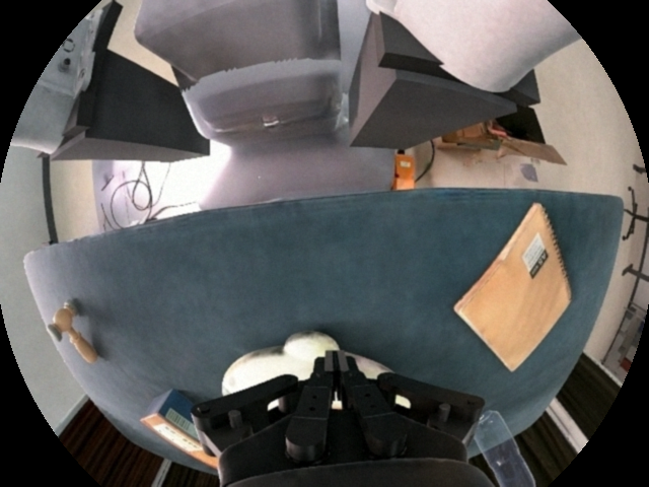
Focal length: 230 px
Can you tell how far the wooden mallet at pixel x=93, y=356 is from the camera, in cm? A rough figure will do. It's 22 cm away.
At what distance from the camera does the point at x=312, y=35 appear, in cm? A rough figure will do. It's 20 cm away.
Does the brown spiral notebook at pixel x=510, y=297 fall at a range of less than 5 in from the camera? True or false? false
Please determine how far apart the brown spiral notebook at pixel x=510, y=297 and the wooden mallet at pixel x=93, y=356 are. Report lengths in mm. ~632 mm
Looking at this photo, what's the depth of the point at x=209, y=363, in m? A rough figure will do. It's roughly 0.22 m from the lens.
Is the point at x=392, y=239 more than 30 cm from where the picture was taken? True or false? false
